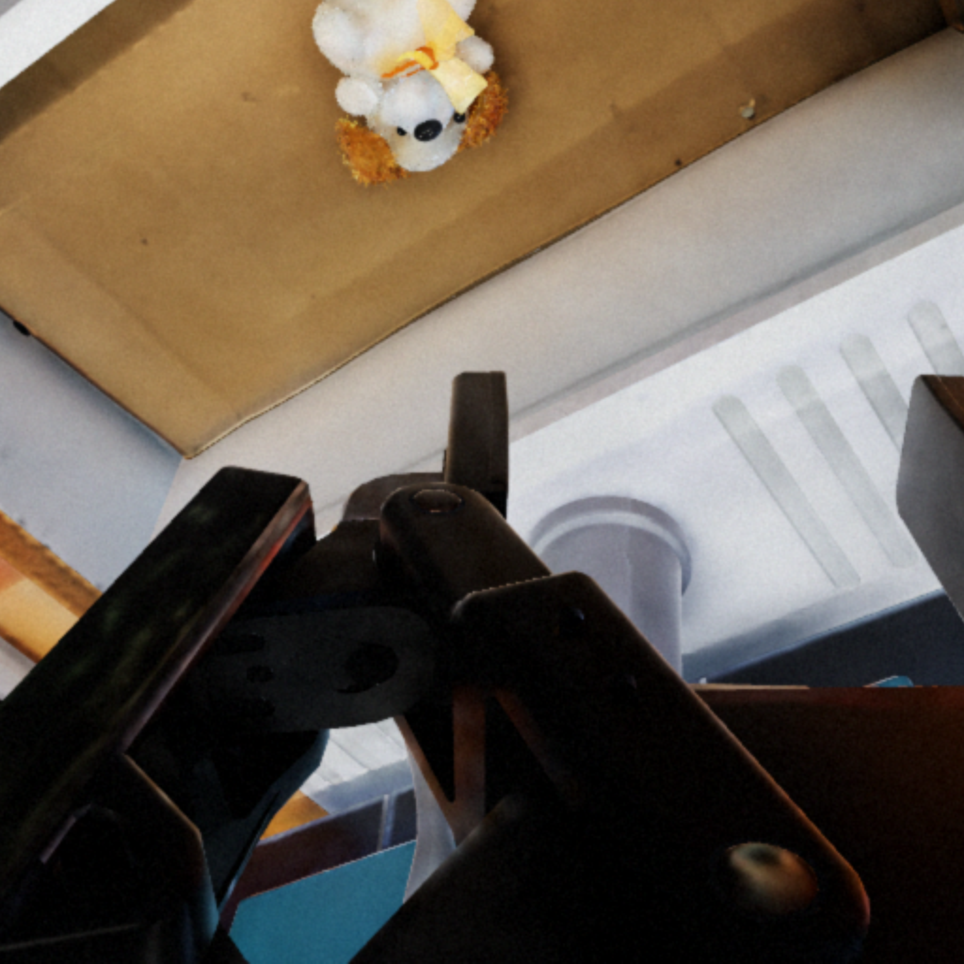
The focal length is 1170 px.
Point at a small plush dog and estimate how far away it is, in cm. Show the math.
Position in the image: (394, 10)
Edge pixels: (337, 84), (493, 50)
Span in pixels = sqrt((493 - 337)^2 + (84 - 50)^2) = 160 px
Actual span: about 4.5 cm
Distance from the camera = focal length * actual span / span in pixels = 1170 * 4.5 / 160 = 32.9 cm
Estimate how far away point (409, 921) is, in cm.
7.6
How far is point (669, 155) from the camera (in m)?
0.379
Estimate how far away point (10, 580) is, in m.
0.368
